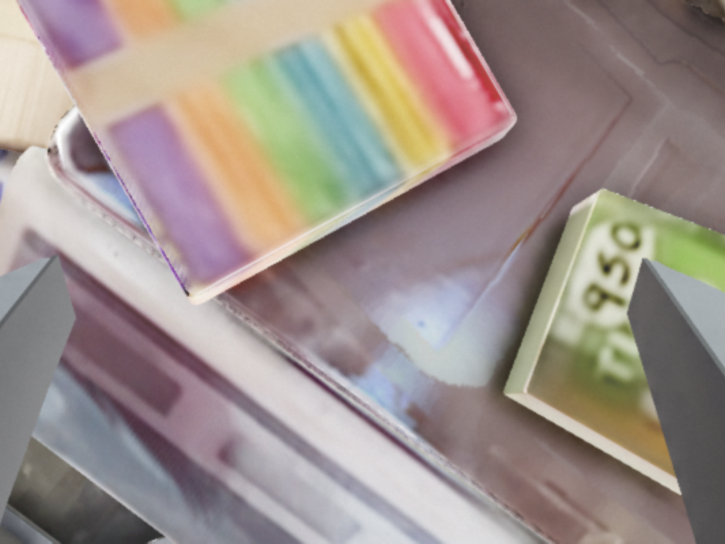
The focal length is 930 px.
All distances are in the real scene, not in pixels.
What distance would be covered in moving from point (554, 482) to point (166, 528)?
15.2cm

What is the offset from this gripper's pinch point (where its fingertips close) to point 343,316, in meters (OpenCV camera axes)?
(-0.004, 0.006, 0.142)

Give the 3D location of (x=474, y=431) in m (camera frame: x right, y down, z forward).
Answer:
(0.032, 0.046, 0.269)

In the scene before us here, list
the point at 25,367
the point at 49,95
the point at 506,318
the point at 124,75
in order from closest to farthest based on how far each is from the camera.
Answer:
the point at 25,367
the point at 124,75
the point at 506,318
the point at 49,95

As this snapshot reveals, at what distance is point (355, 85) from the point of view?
0.855 ft

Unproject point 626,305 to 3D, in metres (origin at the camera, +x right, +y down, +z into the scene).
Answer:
(0.072, 0.009, 0.254)

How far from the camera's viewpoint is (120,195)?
26.7cm

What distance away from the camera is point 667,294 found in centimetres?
11.3

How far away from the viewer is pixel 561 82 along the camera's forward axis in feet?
0.943

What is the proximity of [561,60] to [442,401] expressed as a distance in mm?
112

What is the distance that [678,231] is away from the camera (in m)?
0.259

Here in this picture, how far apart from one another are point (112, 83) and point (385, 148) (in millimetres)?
77

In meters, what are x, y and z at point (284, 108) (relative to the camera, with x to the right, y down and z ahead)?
(-0.022, -0.046, 0.257)

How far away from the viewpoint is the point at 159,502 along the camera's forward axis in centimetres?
33.6

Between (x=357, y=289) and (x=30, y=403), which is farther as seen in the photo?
(x=357, y=289)

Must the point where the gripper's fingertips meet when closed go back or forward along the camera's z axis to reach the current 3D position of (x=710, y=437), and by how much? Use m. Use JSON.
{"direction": "back", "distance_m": 0.025}

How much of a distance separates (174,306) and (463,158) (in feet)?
0.324

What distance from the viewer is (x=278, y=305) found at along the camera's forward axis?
0.878 ft

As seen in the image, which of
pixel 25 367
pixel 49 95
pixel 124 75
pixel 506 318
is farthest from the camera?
pixel 49 95

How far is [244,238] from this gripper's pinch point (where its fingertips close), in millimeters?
128

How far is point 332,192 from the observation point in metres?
0.255

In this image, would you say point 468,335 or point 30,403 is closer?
point 30,403

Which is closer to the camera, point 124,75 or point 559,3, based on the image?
point 124,75

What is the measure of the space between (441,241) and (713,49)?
0.109 meters

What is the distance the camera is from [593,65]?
28.9 centimetres

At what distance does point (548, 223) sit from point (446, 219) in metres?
0.031

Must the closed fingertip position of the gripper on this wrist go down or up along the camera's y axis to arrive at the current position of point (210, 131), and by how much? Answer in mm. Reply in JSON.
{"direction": "up", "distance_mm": 45}
